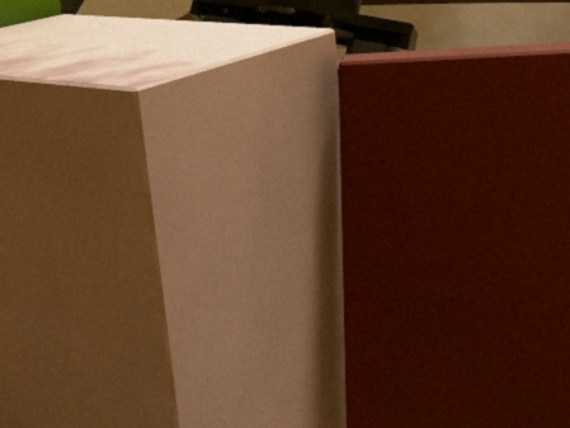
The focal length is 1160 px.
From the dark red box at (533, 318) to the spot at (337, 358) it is 3.1 in.
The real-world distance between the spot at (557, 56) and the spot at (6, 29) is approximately 8.0 in.
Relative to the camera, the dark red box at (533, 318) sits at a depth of 15.2 in.
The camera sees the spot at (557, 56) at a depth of 14.8 in.
